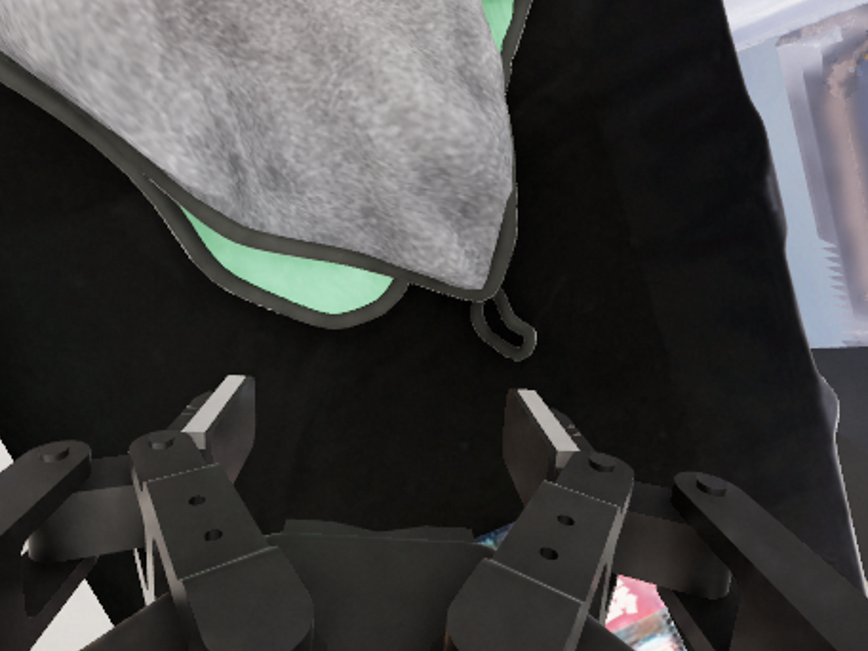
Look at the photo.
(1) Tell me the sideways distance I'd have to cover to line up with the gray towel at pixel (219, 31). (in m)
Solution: left 0.062
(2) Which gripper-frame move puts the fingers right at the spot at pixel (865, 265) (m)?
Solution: right 0.355; up 0.008; forward 0.236
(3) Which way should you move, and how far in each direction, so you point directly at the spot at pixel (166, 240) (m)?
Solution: left 0.099; up 0.041
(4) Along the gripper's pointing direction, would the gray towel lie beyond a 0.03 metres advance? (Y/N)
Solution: Y.
